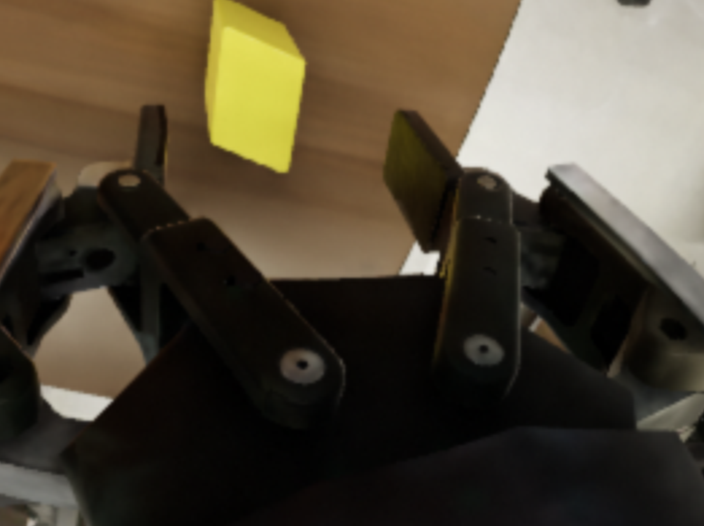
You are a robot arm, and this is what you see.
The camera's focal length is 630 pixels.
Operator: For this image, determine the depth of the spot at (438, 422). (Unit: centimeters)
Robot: 8.3 cm
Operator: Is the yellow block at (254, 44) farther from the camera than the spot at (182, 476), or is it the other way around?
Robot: The yellow block at (254, 44)
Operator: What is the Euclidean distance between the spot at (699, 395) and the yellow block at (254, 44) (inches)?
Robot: 5.8 in
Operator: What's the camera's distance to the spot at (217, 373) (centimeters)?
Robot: 8.4 cm
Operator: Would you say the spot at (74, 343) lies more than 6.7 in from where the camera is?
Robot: Yes
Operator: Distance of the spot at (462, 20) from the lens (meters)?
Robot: 0.231 m
